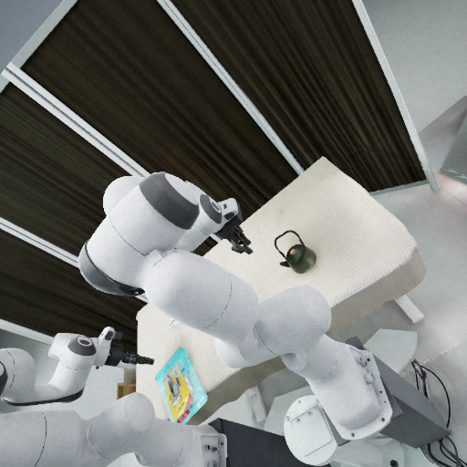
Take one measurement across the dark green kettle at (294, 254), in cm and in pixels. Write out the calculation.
True span ≈ 16.0 cm
Opposite edges: (277, 236), (309, 271)
Span in the image = √((309 − 277)² + (271 − 236)²) = 47 px
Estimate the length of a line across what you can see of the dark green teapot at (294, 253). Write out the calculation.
True span ≈ 6.4 cm
Opposite edges: (289, 259), (302, 246)
Span in the image = √((302 − 289)² + (259 − 246)²) = 18 px
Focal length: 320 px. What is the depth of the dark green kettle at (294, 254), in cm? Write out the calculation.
Depth = focal length × true span / span in the image = 320 × 16.0 / 47 = 108.9 cm
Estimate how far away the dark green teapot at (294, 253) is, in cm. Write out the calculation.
Depth = focal length × true span / span in the image = 320 × 6.4 / 18 = 113.8 cm
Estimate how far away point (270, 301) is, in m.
0.62
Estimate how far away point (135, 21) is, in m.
1.26
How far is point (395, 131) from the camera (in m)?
1.52
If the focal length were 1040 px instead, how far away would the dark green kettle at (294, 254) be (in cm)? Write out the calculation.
Depth = focal length × true span / span in the image = 1040 × 16.0 / 47 = 354.0 cm
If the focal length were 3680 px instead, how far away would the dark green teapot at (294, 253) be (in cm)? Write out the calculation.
Depth = focal length × true span / span in the image = 3680 × 6.4 / 18 = 1308.4 cm
